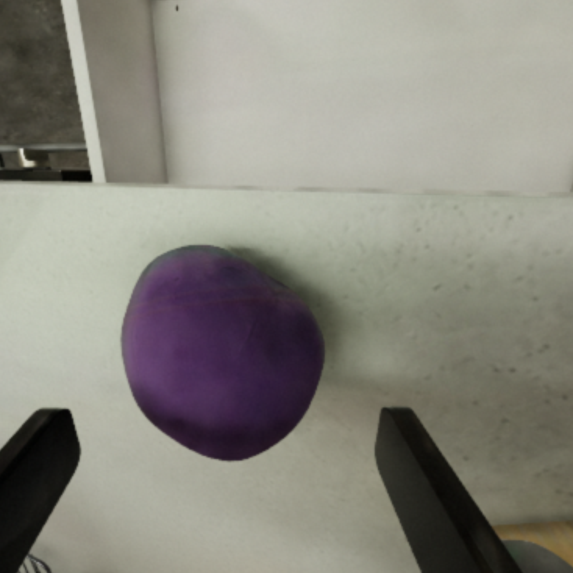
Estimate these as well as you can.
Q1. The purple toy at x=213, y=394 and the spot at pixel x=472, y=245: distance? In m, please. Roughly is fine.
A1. approximately 0.11 m

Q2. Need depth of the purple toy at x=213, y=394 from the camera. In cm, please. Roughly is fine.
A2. approximately 8 cm

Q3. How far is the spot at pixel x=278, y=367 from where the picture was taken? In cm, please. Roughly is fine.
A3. approximately 9 cm

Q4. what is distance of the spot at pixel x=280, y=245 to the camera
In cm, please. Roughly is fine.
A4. approximately 12 cm

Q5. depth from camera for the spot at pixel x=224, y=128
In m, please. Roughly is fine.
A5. approximately 0.24 m

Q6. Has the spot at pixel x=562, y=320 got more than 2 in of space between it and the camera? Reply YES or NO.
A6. YES

